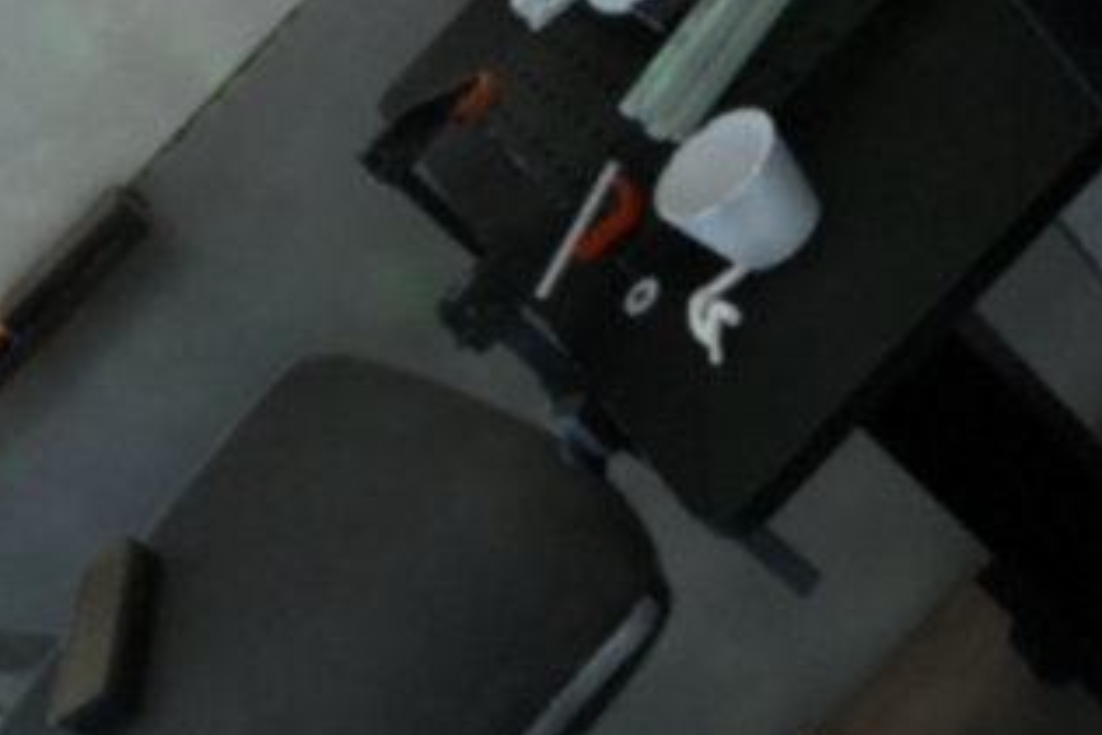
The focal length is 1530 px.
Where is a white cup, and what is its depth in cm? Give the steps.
Pixel: (701, 197)
Edge pixels: (694, 133), (776, 265)
Span in the image = √((776 − 694)² + (265 − 133)²) = 155 px
Physical span ≈ 6.7 cm
Distance = focal length × physical span ÷ span in the image = 1530 × 6.7 ÷ 155 = 66.1 cm
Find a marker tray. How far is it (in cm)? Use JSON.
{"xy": [5, 362], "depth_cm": 108.6}
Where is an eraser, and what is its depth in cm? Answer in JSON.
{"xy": [106, 593], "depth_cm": 101.0}
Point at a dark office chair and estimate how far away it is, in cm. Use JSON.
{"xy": [435, 586], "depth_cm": 83.0}
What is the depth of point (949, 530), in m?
1.545
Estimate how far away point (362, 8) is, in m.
1.187
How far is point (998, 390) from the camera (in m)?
0.913
